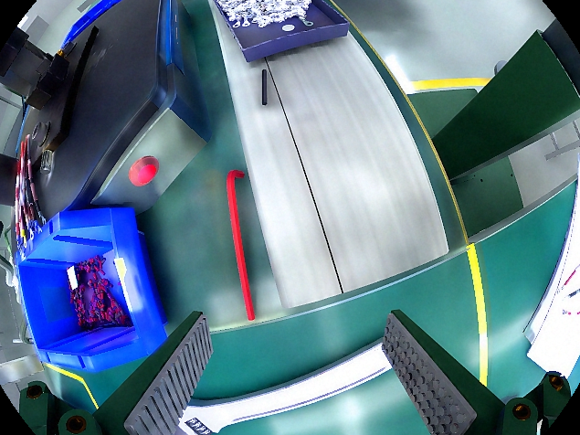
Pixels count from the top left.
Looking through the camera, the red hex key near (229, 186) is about 6 inches away.
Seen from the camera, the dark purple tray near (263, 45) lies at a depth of 6 inches.
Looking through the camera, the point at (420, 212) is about 6 inches away.
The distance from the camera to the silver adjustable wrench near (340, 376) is 6 inches.
